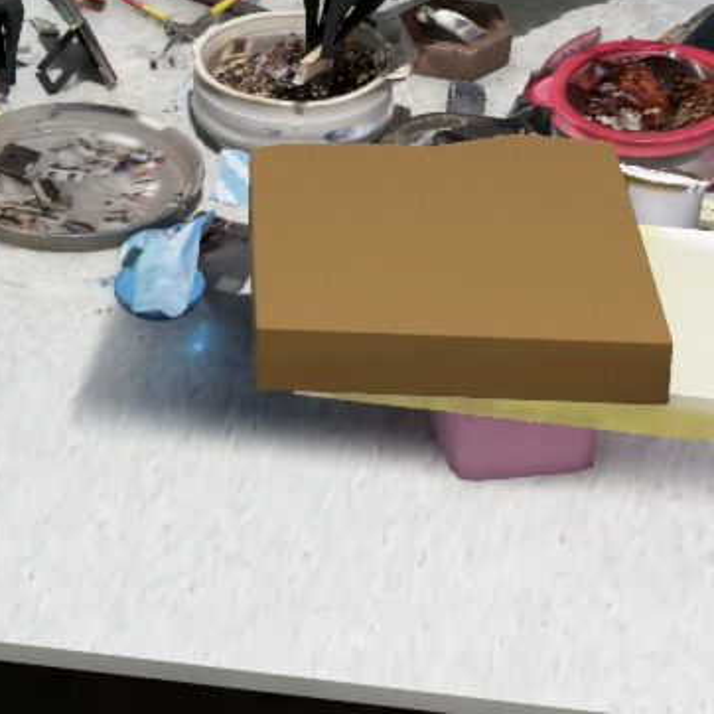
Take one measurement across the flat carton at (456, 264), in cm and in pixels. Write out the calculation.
Real size ≈ 32.8 cm
Edge pixels: (250, 256), (652, 272)
Size in pixels = √((652 − 250)² + (272 − 256)²) = 402 px
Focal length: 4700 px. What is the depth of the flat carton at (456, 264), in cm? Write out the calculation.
Distance from the camera = focal length × real size ÷ size in pixels = 4700 × 32.8 ÷ 402 = 383.5 cm
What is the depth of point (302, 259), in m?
3.86
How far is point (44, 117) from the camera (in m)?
4.43
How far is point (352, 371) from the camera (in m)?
3.79
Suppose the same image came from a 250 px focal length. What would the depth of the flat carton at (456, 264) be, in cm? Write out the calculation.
Distance from the camera = focal length × real size ÷ size in pixels = 250 × 32.8 ÷ 402 = 20.4 cm
